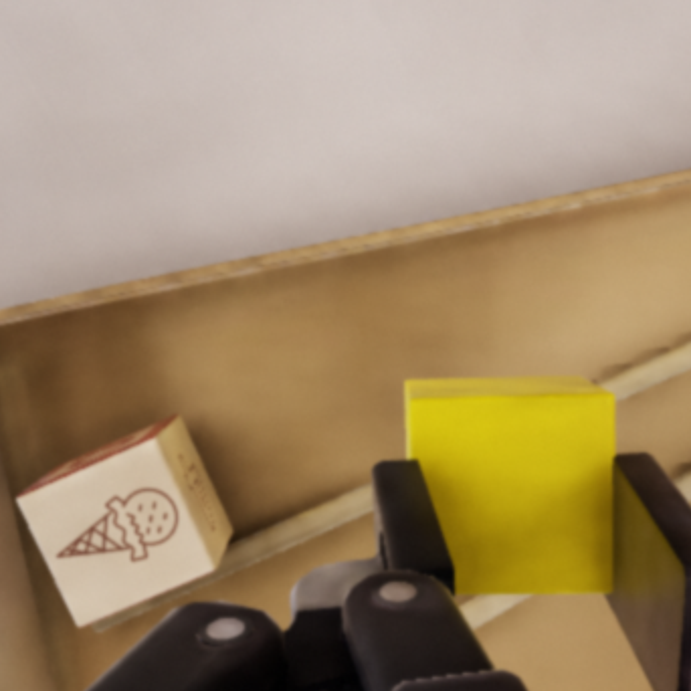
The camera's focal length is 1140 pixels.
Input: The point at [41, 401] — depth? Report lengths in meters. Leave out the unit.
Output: 0.234
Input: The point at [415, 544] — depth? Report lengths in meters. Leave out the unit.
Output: 0.137
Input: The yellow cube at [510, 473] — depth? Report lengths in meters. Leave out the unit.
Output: 0.164
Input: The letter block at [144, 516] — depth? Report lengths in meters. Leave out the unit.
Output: 0.202
